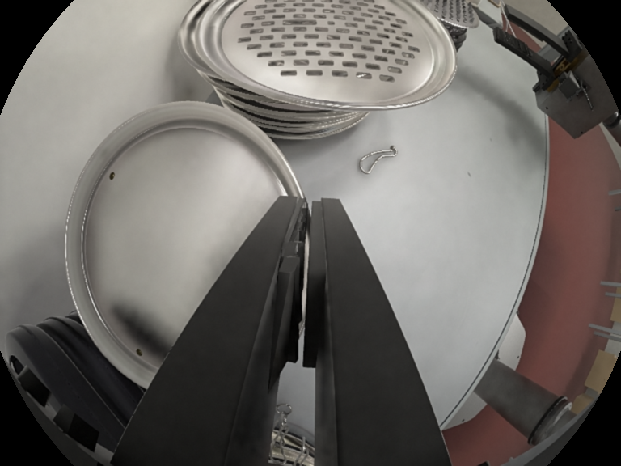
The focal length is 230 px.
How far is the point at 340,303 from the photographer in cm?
2.7

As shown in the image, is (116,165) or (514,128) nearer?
(116,165)

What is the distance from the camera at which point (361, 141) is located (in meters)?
0.189

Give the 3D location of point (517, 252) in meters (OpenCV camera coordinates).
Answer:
(0.236, 0.022, 0.186)

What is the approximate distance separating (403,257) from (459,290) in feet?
0.241

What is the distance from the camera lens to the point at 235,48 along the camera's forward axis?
9.0 cm

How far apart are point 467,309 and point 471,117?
0.209 meters

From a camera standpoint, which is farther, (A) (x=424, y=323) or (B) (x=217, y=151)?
(A) (x=424, y=323)

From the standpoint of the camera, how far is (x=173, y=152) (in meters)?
0.093

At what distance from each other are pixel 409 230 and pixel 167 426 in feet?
0.659

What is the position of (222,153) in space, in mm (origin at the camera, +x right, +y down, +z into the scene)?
(-40, -36, 94)

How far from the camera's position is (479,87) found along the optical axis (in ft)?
0.638

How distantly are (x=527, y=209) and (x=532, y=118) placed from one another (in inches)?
6.27

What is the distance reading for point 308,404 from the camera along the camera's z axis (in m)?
0.178

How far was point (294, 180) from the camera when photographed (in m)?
0.082

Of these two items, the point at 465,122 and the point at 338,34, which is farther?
the point at 465,122

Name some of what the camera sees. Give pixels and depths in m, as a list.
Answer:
- round slotted metal plate (226, 56): 0.089 m

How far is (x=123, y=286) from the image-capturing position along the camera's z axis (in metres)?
0.090
